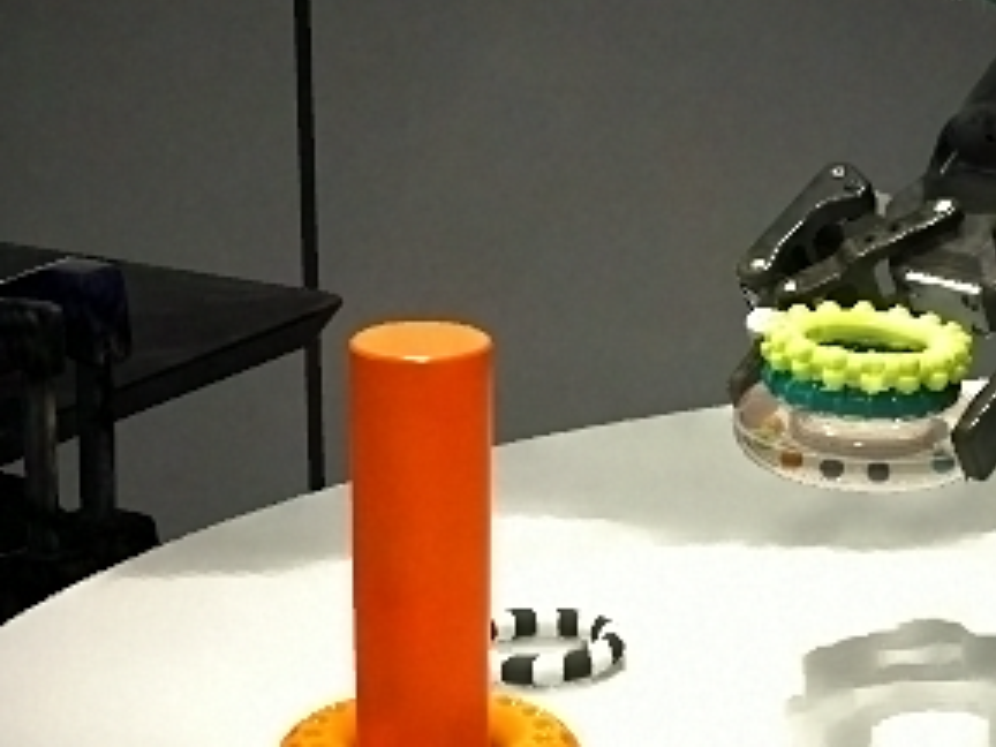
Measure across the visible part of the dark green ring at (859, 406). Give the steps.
Real size ≈ 6.1 cm
Opposite edges: (764, 384), (953, 405)
Size in the image = √((953 − 764)² + (405 − 384)²) = 190 px
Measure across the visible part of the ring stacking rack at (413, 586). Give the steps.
Real size ≈ 3.9 cm
Opposite edges: (352, 534), (490, 534)
Size in the image = 490 − 352 = 138 px
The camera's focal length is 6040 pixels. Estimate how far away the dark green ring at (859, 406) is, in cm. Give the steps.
Depth = focal length × real size ÷ size in the image = 6040 × 6.1 ÷ 190 = 193.9 cm
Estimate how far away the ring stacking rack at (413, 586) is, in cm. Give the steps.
Depth = focal length × real size ÷ size in the image = 6040 × 3.9 ÷ 138 = 170.7 cm
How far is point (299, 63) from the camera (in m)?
3.402
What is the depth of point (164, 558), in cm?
215.7
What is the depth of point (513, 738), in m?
1.749
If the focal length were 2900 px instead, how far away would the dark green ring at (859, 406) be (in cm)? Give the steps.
Depth = focal length × real size ÷ size in the image = 2900 × 6.1 ÷ 190 = 93.1 cm
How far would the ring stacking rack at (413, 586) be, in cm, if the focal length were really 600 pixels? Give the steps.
Depth = focal length × real size ÷ size in the image = 600 × 3.9 ÷ 138 = 17.0 cm
